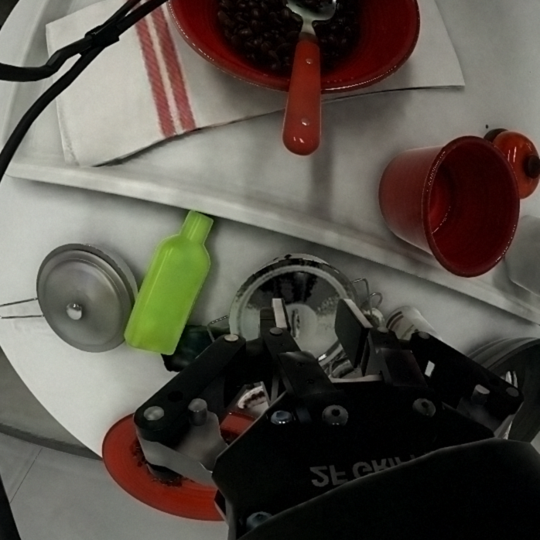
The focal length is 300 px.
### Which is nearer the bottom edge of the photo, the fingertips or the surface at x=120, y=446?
the surface at x=120, y=446

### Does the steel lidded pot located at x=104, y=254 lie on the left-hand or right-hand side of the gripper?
left

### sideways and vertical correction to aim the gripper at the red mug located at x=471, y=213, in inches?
right: 5.8 inches; up: 2.5 inches

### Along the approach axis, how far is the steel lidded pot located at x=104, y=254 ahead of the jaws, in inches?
about 2.2 inches

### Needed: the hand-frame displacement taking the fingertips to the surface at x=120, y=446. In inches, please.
left: 7.4 inches; down: 8.4 inches; forward: 2.7 inches

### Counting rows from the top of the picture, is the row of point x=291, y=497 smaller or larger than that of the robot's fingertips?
larger

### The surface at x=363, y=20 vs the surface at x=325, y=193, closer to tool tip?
the surface at x=325, y=193

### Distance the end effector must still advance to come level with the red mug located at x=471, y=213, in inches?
about 2.1 inches

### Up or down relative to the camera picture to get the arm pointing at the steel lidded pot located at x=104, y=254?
up

